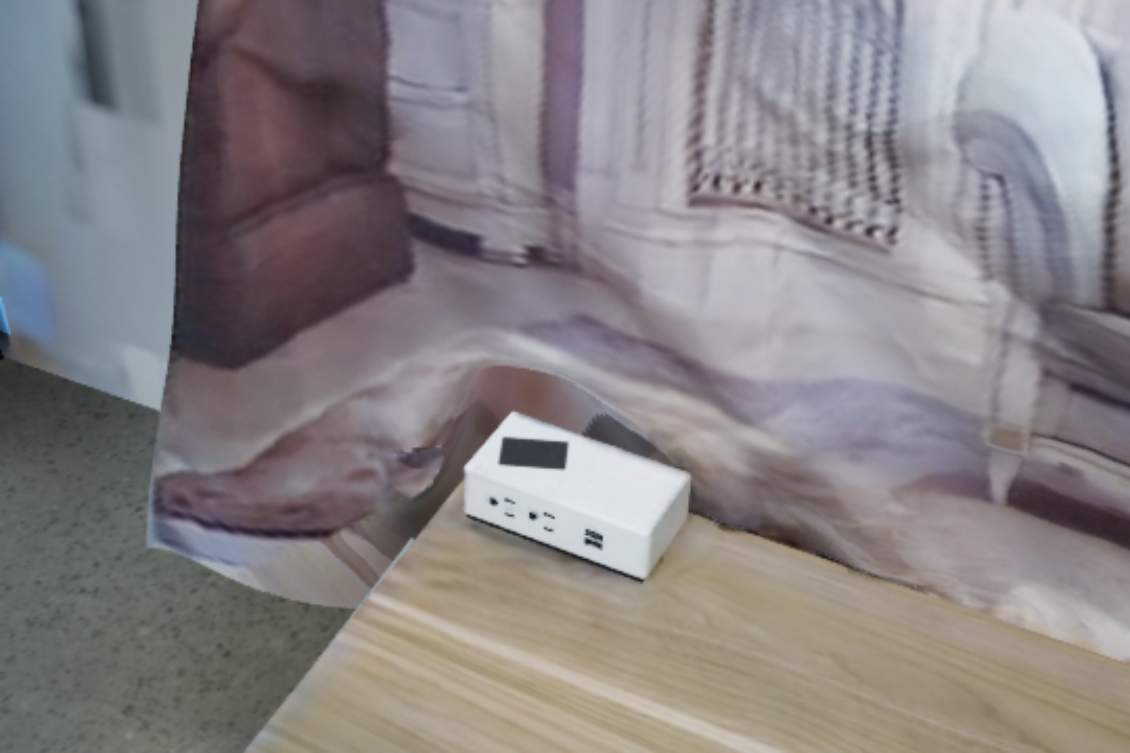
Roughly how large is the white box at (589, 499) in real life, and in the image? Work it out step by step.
True size ≈ 14.9 cm
Edge pixels: (473, 456), (677, 532)
Size in the image = √((677 - 473)² + (532 - 456)²) = 218 px
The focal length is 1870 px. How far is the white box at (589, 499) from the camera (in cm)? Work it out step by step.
Depth = focal length · true size / size in the image = 1870 · 14.9 / 218 = 127.8 cm
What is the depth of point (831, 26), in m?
1.046
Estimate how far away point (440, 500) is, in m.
1.438
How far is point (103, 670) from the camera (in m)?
2.295
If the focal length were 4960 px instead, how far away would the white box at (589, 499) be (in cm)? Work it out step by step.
Depth = focal length · true size / size in the image = 4960 · 14.9 / 218 = 339.0 cm
